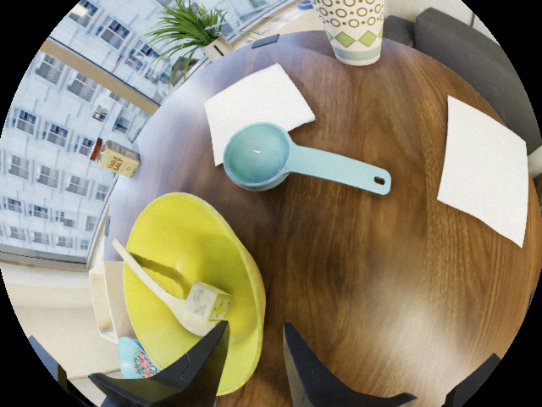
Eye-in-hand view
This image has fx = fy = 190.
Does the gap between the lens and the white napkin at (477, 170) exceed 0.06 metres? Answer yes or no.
yes

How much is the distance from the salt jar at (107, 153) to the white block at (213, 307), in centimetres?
31.5 centimetres or so.

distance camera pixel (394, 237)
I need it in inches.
Depth: 5.0 inches.

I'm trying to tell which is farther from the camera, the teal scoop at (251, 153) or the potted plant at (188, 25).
The potted plant is deeper.

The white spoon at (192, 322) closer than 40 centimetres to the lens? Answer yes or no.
yes

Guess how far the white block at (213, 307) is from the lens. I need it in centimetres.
The camera is 14.0 centimetres from the white block at (213, 307).

